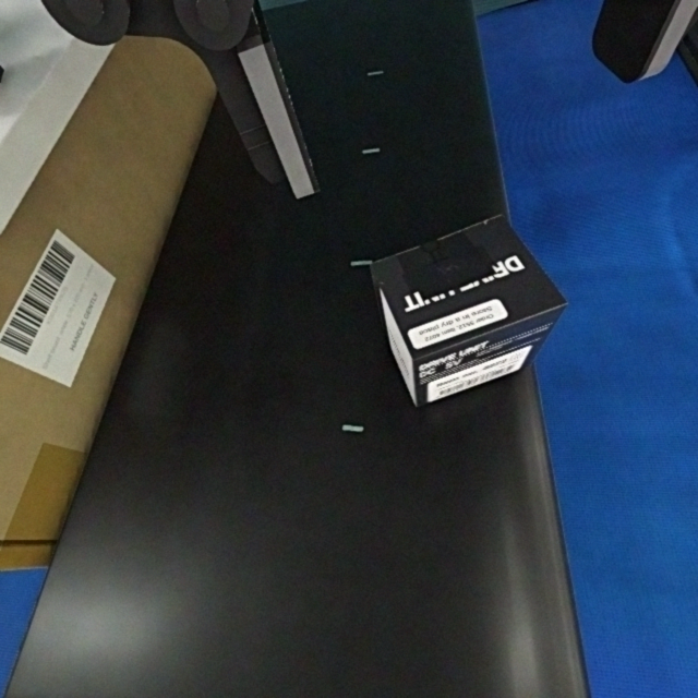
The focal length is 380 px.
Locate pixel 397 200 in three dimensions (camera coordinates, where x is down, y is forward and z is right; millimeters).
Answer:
(-95, 238, 31)

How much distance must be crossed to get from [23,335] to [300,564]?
162mm

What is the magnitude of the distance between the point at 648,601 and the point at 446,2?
46.7 cm

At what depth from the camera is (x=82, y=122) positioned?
0.208 m

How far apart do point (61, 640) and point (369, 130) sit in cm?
33.7

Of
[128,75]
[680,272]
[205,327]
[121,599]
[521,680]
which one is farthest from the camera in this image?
[680,272]

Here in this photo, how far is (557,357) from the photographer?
256 mm

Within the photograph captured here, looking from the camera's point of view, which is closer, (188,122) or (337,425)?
(337,425)

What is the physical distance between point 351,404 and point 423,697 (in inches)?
4.38

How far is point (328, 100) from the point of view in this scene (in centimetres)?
30.0

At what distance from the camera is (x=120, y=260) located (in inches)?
9.09

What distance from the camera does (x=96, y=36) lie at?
62 mm

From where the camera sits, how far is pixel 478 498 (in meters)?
0.156

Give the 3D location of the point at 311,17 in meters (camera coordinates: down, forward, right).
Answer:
(-0.324, 0.368, -0.037)

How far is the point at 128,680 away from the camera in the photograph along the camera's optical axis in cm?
15.0

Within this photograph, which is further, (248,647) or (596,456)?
(596,456)

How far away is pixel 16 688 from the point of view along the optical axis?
15.6 centimetres
